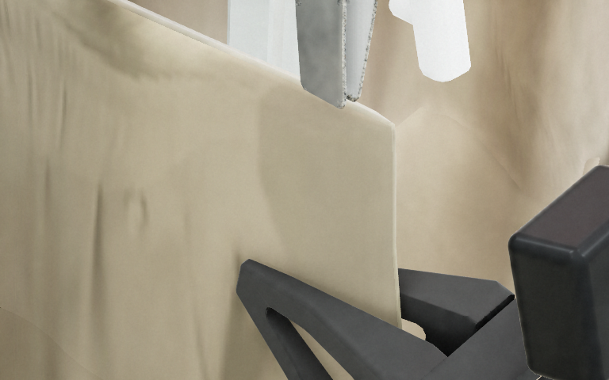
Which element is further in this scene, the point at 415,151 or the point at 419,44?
the point at 415,151

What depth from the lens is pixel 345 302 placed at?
0.514 m

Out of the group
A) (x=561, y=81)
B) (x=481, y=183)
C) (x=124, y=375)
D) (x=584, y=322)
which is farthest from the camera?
(x=481, y=183)

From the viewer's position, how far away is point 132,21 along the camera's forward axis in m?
0.538

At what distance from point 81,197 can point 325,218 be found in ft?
0.396

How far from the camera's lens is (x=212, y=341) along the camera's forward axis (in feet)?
1.871

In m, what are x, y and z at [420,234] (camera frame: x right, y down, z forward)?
(0.068, 0.026, 1.051)

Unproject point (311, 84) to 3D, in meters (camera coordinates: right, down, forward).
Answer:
(0.002, -0.028, 0.473)

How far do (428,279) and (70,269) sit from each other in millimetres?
159

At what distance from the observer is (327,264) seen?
0.521 meters

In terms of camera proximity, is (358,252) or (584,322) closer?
(584,322)

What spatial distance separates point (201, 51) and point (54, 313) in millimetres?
163

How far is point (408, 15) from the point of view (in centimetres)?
43.6

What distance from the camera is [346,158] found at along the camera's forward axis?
1.628 feet

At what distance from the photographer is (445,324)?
1.670ft

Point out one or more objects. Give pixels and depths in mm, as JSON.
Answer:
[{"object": "white clip hanger", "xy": [335, 51], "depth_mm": 458}]

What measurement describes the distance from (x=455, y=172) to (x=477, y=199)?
2.0cm

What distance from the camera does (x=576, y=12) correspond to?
0.933 metres
